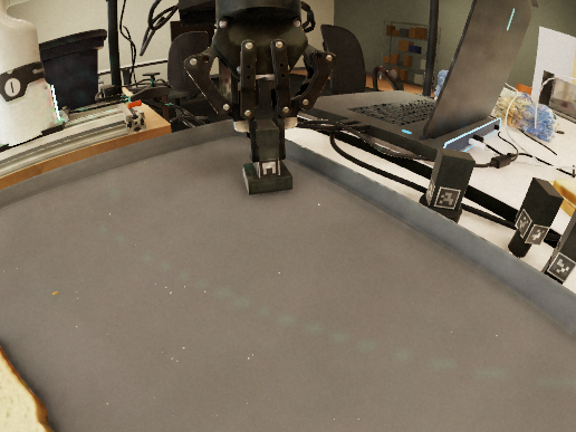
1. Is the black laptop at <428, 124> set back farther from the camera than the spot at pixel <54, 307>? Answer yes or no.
yes
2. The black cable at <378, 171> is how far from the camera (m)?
0.283 m
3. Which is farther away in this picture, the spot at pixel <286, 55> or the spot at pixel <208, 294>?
the spot at pixel <286, 55>
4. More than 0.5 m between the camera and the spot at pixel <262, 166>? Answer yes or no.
no
